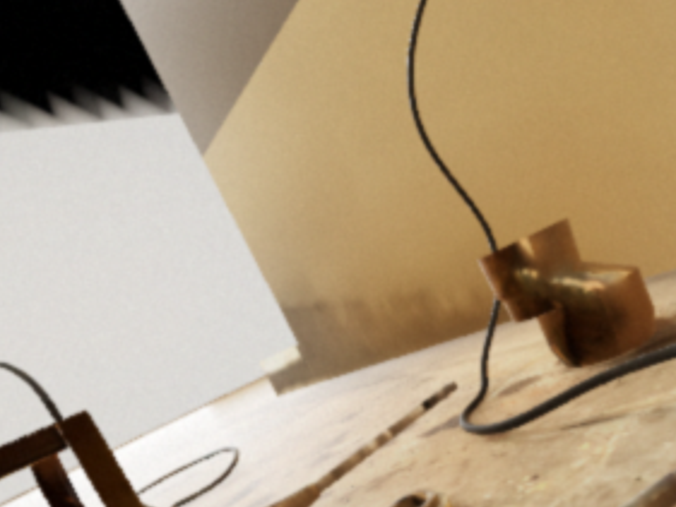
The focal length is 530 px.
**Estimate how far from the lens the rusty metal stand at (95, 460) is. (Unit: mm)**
604

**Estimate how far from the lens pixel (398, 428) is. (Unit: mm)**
427

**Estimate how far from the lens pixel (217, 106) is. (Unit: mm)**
1517

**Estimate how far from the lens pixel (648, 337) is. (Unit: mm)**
399

